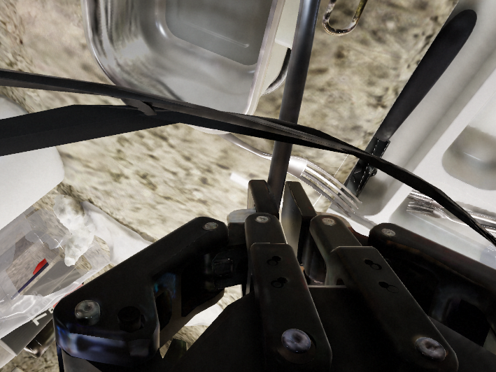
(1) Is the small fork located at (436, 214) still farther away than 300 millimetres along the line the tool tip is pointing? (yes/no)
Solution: No
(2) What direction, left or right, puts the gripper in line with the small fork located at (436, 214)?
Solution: Right
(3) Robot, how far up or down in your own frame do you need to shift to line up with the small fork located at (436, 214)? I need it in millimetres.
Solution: Down by 106 millimetres
